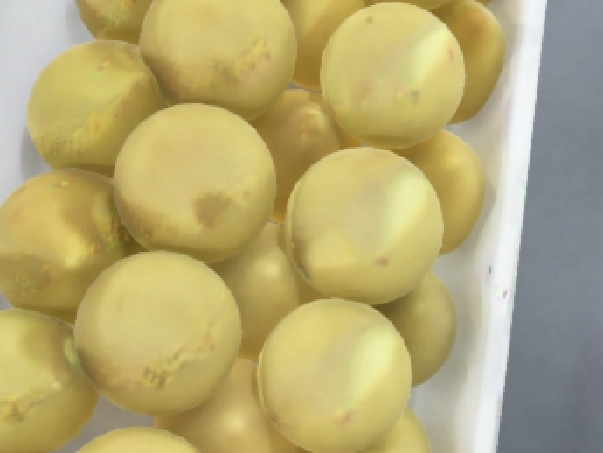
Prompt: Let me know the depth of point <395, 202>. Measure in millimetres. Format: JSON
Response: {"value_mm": 401}

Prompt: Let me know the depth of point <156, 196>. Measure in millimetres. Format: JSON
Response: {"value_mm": 401}

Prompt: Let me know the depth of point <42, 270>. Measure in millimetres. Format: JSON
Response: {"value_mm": 410}

